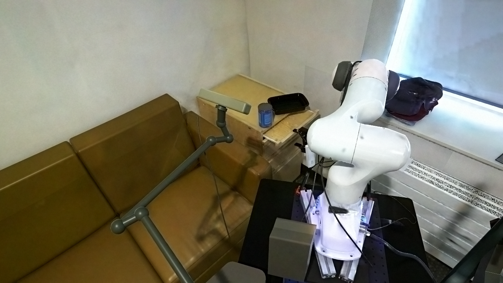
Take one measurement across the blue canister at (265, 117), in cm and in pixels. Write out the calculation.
Actual size ≈ 13.4 cm
Endpoints: (265, 102), (265, 128)
Size in the image = 128 - 102 = 26 px
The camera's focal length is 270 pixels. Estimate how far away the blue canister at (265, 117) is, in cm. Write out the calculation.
Distance from the camera = focal length * actual size / size in the image = 270 * 13.4 / 26 = 139.2 cm
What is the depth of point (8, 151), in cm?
119.5
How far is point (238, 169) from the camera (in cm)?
137.5
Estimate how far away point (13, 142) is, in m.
1.194
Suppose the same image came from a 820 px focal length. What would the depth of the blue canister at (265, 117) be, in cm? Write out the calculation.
Distance from the camera = focal length * actual size / size in the image = 820 * 13.4 / 26 = 422.6 cm
